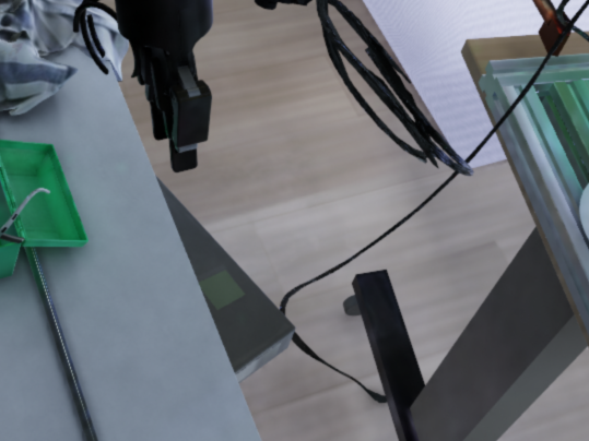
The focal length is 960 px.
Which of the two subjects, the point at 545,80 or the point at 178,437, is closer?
the point at 178,437

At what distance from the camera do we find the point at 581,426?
1.694 metres

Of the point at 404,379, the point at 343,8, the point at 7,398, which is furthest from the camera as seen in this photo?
the point at 404,379

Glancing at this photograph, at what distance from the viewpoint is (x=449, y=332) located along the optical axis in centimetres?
175.2

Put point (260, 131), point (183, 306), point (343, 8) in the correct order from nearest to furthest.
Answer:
1. point (343, 8)
2. point (183, 306)
3. point (260, 131)

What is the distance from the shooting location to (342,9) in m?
0.697

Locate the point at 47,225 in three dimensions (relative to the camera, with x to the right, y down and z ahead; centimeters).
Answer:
(-26.8, 0.5, 103.0)

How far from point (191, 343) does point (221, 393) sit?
0.063 meters

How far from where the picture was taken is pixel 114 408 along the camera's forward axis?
0.951 metres

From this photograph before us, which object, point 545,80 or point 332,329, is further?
point 332,329

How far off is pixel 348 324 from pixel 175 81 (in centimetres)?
105.2

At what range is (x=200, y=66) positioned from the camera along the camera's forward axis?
2.001 m

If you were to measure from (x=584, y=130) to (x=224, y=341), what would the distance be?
48.4cm

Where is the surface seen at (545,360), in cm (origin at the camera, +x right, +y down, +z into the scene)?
(29.6, 16.5, 114.1)

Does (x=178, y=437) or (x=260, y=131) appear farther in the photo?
(x=260, y=131)

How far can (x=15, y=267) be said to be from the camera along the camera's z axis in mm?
1016

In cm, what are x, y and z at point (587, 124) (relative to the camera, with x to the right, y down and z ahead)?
(33.1, -10.8, 109.0)

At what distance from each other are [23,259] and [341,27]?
4.156ft

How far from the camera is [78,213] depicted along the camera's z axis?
1.032 metres

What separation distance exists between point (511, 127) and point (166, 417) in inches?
19.45

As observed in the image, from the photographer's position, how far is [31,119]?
3.690 ft

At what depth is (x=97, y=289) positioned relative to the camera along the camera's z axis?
3.342 feet

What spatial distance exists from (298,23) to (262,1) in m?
1.420
